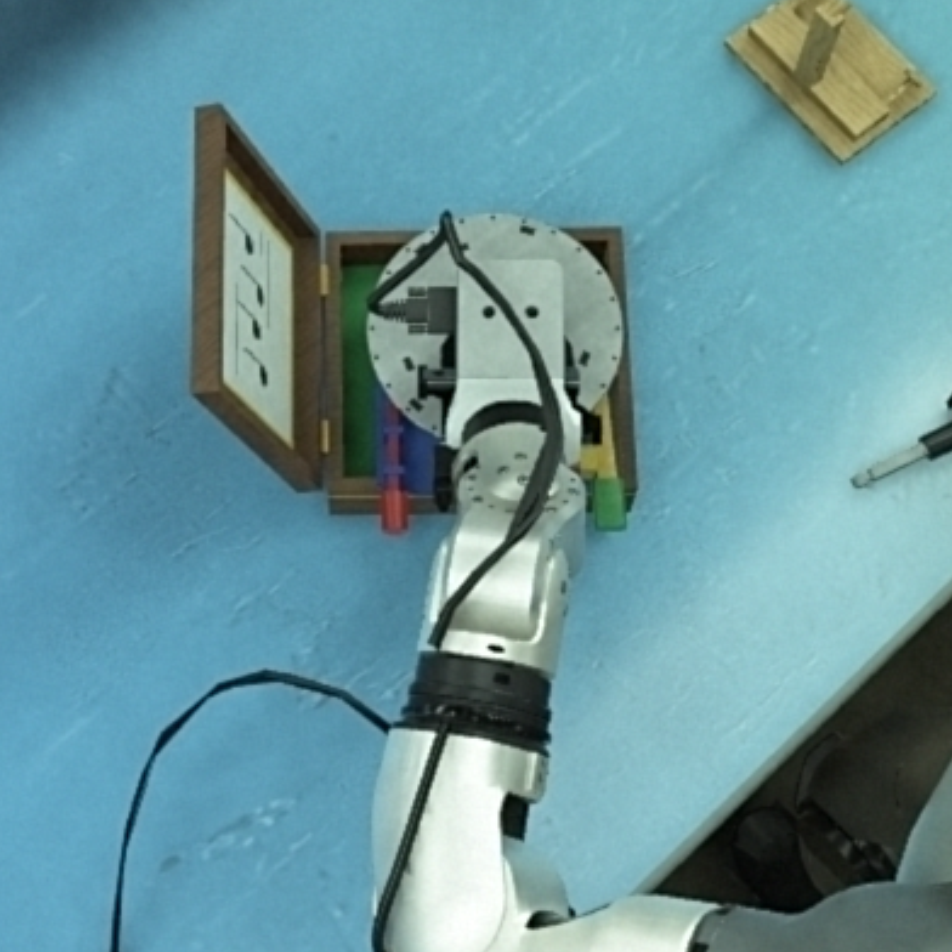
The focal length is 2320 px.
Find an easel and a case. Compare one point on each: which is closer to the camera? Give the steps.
Easel: at (802, 37), depth ≈ 133.1 cm
Case: at (256, 214), depth ≈ 120.2 cm
Comparison: 120.2 < 133.1
Closer to the camera: case
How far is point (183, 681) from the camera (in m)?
1.231
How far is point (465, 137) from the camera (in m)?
1.341
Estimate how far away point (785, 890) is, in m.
1.866
